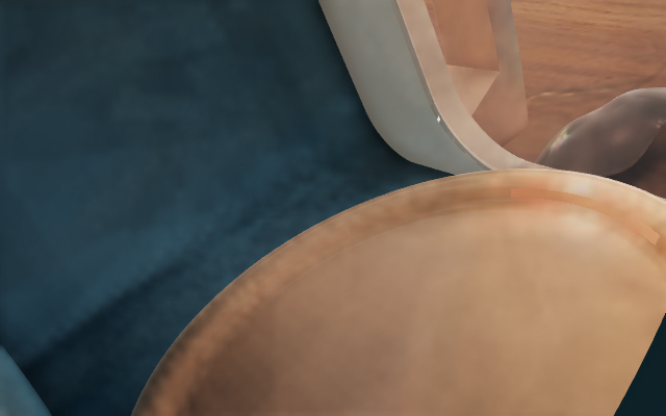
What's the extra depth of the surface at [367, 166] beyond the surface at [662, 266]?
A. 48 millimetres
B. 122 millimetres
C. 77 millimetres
C. 77 millimetres
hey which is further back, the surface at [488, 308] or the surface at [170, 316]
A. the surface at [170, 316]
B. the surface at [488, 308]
A. the surface at [170, 316]
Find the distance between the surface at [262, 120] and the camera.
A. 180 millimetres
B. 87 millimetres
A. 180 millimetres
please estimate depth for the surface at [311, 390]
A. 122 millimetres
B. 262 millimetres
A. 122 millimetres
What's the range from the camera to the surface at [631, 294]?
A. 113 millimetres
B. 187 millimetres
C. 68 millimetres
A. 113 millimetres
